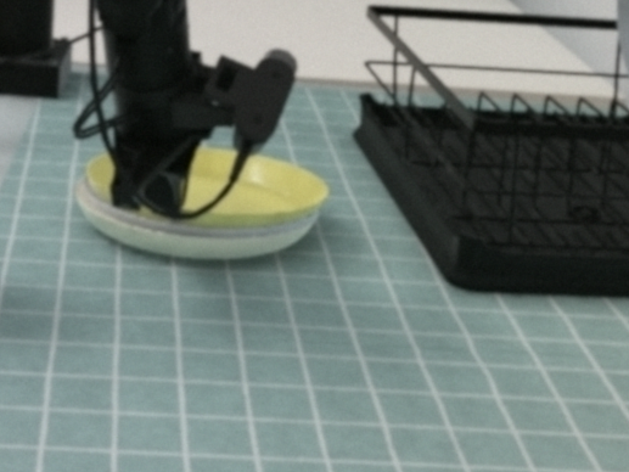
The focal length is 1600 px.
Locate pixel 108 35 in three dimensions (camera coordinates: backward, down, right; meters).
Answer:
(-1.015, -0.128, -0.131)

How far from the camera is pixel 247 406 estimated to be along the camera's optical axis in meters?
0.955

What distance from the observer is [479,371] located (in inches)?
41.00

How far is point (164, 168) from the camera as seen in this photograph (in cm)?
108.5

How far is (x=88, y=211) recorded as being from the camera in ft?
3.917

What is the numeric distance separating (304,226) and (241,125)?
0.643 ft

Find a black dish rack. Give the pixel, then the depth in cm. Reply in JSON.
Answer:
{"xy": [623, 134], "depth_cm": 116.0}

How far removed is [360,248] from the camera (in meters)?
1.243

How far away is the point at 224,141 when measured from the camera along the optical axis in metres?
1.486

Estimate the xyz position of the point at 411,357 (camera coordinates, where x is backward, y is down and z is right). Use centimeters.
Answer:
(-105.2, 7.9, 6.3)

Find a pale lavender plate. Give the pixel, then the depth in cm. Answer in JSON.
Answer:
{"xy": [142, 223], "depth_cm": 116.5}

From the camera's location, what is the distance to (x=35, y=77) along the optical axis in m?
1.557

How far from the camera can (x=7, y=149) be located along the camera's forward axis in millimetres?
1399
